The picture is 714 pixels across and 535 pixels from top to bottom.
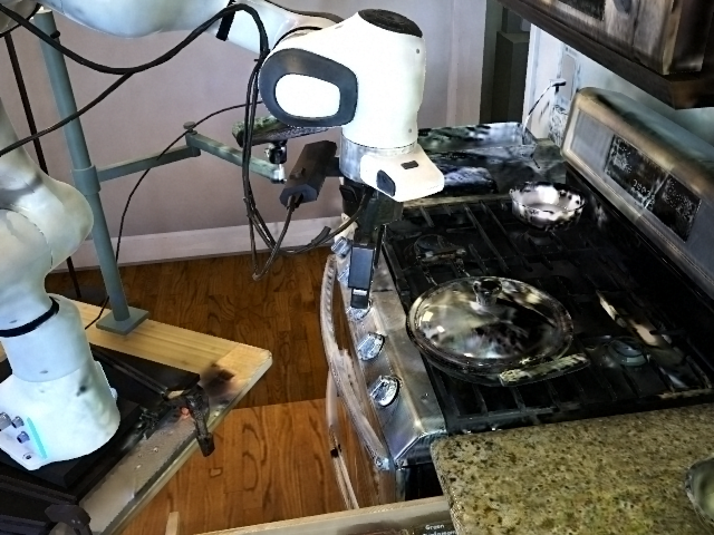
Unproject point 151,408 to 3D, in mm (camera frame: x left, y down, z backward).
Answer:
(351, 240, -1224)

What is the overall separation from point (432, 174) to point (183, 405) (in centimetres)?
62.5

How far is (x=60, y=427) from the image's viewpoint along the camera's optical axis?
1.058m

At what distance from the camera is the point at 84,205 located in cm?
102.4

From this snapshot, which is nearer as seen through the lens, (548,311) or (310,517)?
(310,517)

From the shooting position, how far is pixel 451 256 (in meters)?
1.309

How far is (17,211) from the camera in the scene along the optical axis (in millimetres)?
937

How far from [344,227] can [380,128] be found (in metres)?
0.115

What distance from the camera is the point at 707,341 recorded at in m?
1.247

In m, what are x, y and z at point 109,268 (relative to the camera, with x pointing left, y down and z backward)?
(0.487, 0.001, -1.417)

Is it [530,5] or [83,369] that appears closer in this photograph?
[83,369]

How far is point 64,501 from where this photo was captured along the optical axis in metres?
1.049

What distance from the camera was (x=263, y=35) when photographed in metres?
0.782

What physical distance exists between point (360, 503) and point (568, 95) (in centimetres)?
123.8

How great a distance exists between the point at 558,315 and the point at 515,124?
106.1 cm

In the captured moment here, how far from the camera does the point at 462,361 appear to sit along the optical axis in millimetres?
1101
